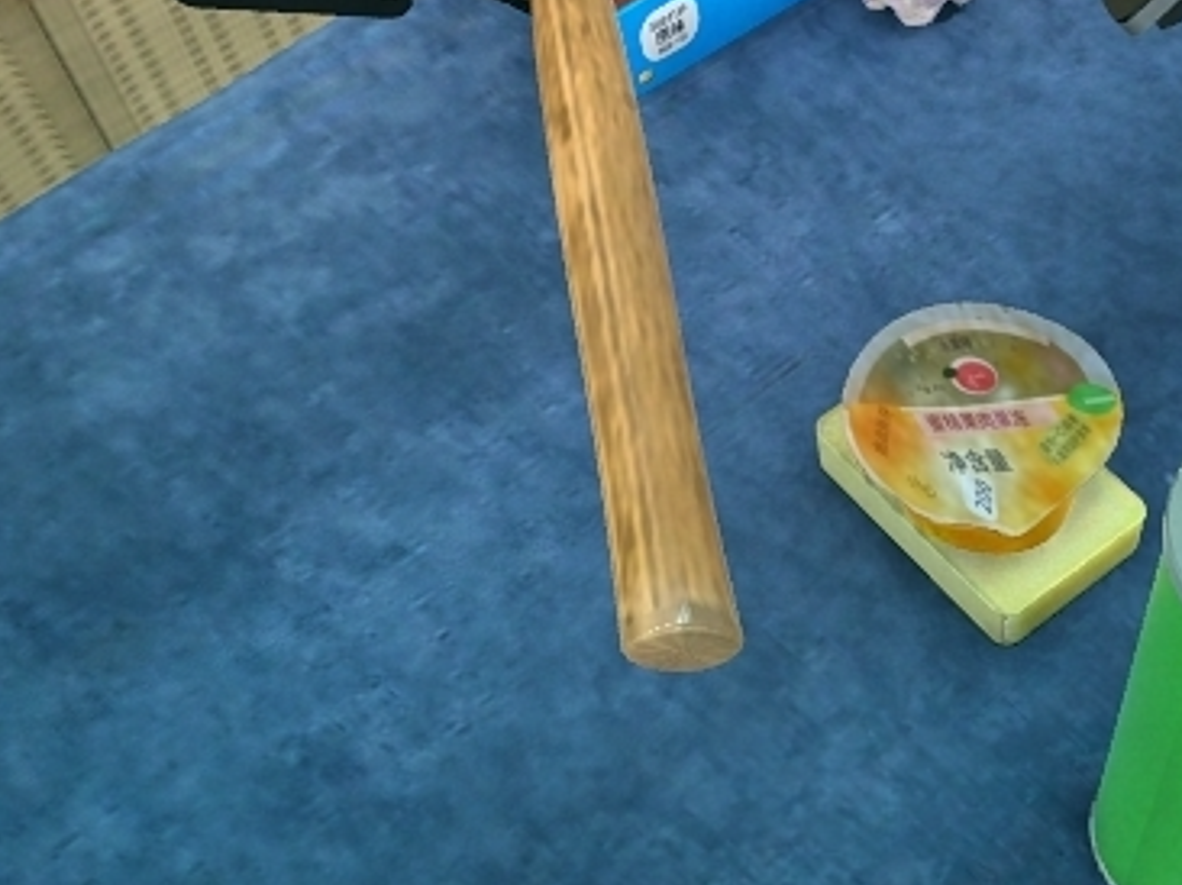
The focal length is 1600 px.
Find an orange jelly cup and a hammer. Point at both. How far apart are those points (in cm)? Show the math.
Orange jelly cup: at (957, 398), depth ~ 58.0 cm
Hammer: at (676, 518), depth ~ 32.5 cm
Gap in the image plane ~ 9.6 cm
Depth gap = 58.0 - 32.5 = 25.5 cm
Total distance = sqrt(gap in the image plane**2 + depth gap**2) = sqrt(9.6**2 + 25.5**2) = 27.2 cm
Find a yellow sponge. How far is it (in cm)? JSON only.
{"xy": [1044, 583], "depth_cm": 57.2}
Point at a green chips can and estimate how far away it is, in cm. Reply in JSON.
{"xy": [1164, 838], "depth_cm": 47.4}
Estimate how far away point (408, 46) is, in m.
0.803
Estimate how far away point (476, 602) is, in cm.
61.9
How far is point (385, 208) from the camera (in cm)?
74.2
